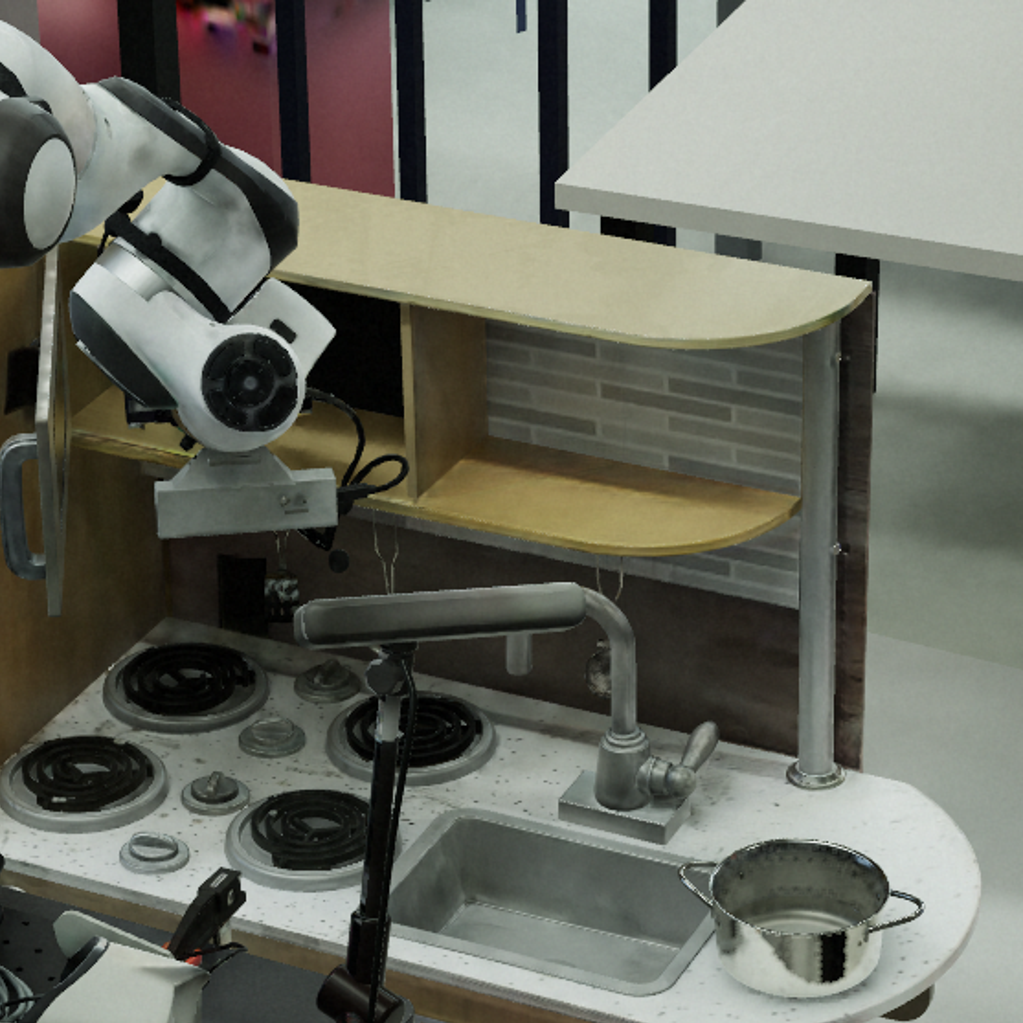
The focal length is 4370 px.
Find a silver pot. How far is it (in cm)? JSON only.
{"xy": [759, 910], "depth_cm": 321.4}
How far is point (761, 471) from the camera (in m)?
3.290
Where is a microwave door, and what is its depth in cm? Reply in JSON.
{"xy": [54, 388], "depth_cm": 318.4}
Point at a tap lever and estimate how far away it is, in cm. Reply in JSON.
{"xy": [708, 739], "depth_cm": 333.7}
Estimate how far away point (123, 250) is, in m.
3.047
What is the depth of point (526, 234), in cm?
329.8
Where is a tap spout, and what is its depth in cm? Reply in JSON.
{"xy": [608, 621], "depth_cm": 327.1}
